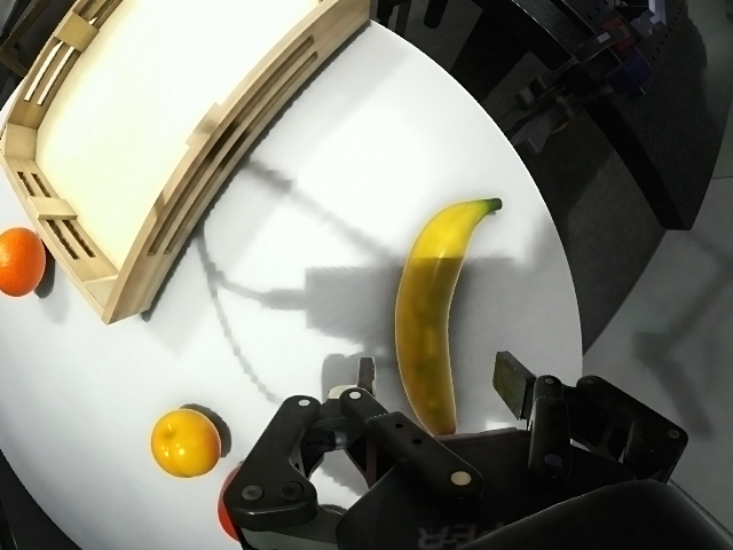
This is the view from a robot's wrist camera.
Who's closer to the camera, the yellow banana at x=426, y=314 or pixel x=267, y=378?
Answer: That would be the yellow banana at x=426, y=314.
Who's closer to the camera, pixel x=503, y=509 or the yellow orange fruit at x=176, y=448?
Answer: That would be pixel x=503, y=509.
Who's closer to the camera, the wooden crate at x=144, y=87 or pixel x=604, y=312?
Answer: That would be the wooden crate at x=144, y=87.
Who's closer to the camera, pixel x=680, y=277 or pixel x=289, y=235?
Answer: That would be pixel x=289, y=235.
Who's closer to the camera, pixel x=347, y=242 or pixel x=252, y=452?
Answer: That would be pixel x=252, y=452.
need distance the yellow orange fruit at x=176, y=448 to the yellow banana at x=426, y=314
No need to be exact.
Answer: Somewhere around 8 inches.
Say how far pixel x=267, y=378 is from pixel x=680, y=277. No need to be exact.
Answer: Close to 53 inches.
